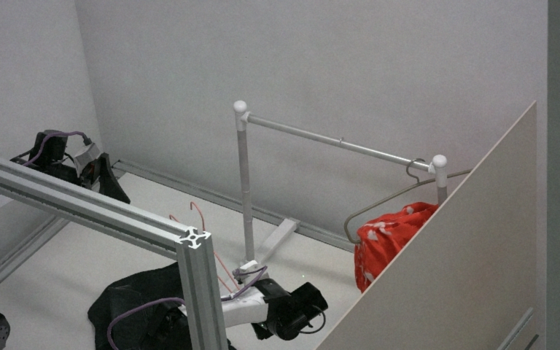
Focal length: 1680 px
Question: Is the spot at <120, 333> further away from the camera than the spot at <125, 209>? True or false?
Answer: True.

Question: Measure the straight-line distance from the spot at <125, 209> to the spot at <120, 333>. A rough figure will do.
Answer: 128 centimeters.

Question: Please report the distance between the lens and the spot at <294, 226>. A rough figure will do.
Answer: 409 centimeters.

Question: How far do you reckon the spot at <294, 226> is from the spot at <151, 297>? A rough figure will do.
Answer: 43 centimeters.

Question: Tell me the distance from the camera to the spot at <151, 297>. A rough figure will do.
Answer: 387 centimeters.

